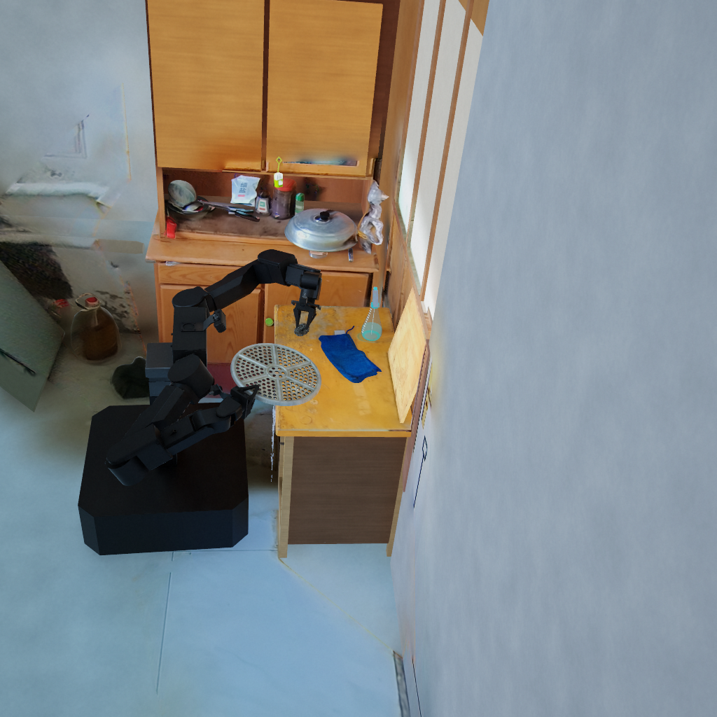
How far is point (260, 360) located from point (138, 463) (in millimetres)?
541

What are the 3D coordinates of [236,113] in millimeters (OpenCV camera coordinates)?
(-465, -931, 3088)

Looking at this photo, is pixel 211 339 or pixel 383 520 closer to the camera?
pixel 383 520

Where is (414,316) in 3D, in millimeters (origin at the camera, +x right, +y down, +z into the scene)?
(194, -145, 2787)

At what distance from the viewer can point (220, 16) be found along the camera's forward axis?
2873mm

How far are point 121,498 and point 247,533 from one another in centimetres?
49.6

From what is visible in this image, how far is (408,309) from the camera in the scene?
2878 millimetres

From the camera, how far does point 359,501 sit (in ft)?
9.69

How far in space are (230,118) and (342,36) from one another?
52.3 cm

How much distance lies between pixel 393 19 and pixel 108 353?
206.3 centimetres

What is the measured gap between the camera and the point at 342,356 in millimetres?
2997

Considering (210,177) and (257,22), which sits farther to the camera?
(210,177)

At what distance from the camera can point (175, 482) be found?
302.8 cm

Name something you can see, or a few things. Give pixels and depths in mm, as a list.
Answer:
- blue cloth [344,363]: 2961 mm
- grey perforated steamer insert [265,371]: 2704 mm
- metal pot lid [311,231]: 3405 mm
- large brown jug [96,328]: 3848 mm

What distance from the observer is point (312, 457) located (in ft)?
9.18

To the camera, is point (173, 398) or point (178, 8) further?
point (178, 8)

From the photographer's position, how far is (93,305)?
3.81 m

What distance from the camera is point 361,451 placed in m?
2.80
